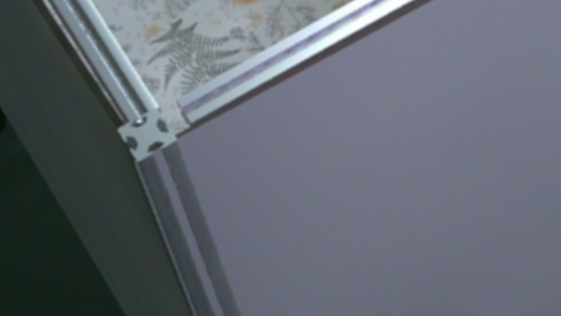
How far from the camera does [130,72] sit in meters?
3.463

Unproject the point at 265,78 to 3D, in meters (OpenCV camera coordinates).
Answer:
(-0.013, -0.070, 3.437)

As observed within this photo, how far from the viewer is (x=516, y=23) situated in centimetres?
354.8

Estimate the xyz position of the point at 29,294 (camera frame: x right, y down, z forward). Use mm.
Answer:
(-343, 186, 5352)

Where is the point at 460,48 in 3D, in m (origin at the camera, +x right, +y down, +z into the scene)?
(0.162, -0.099, 3.533)

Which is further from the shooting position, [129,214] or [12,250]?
[12,250]

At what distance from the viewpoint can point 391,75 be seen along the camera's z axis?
3.511 m

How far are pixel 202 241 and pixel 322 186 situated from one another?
124mm

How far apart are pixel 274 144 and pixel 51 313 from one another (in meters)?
1.866

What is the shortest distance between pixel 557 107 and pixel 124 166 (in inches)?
17.00

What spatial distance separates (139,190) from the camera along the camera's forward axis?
3548 millimetres

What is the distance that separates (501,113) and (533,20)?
13.1 cm

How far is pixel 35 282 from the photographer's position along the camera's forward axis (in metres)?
5.360

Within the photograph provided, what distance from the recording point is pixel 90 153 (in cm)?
378.7

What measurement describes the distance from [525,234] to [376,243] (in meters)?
0.197

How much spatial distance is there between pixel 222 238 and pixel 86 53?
23.0 cm

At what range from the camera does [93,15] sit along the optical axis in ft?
11.480

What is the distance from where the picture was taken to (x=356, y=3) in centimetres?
346.0

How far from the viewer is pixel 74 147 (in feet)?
12.788
